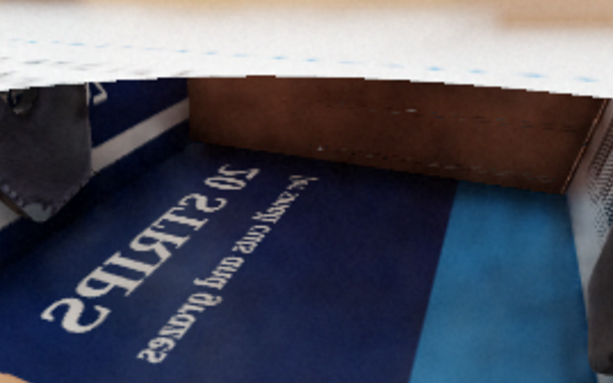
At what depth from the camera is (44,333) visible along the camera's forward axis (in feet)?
0.175

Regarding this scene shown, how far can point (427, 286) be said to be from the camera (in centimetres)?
7.2

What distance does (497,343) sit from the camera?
0.062 metres

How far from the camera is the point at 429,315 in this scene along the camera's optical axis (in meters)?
0.066

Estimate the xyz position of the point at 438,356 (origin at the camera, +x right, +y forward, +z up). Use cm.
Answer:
(1.5, 5.9, -2.1)

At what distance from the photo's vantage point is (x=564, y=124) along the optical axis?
0.315 feet

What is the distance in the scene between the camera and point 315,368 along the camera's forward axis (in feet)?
0.178

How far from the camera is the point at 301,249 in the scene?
78 millimetres

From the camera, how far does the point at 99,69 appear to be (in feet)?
0.058

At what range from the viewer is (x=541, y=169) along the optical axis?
0.327 feet
